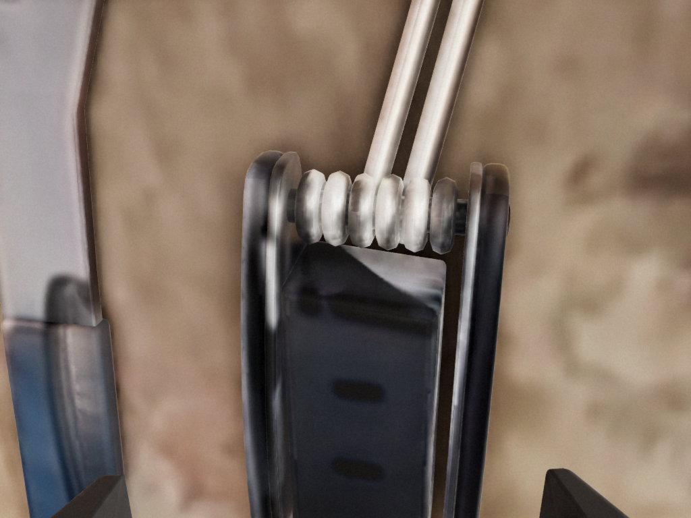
Question: Estimate the depth separation of the spot at (213, 508) relative to the spot at (629, 224).
Answer: 4.2cm

Question: What's the range from the camera to the spot at (319, 251)?
Answer: 13.4cm

Question: Estimate the distance from the camera to the spot at (236, 359).
Answer: 15.6cm

